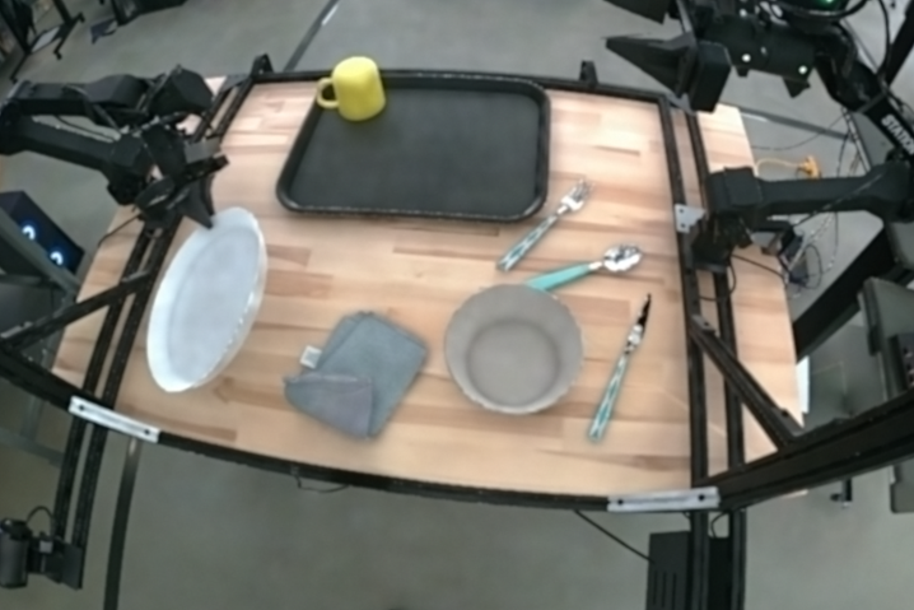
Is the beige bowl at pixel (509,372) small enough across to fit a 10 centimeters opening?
Nope
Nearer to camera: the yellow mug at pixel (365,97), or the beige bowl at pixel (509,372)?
beige bowl
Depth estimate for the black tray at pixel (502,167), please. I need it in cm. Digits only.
79.5
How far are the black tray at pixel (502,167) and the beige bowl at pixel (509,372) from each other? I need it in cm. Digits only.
35.2
